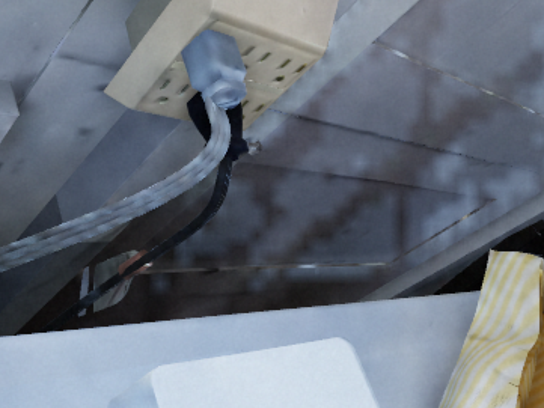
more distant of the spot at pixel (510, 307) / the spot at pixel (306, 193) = The spot at pixel (306, 193).
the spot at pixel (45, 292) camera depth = 595 mm.
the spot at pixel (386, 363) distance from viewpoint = 396 mm.
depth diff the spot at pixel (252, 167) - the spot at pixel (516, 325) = 221 mm.
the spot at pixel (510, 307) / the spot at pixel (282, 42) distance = 259 mm.
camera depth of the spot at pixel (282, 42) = 325 mm.
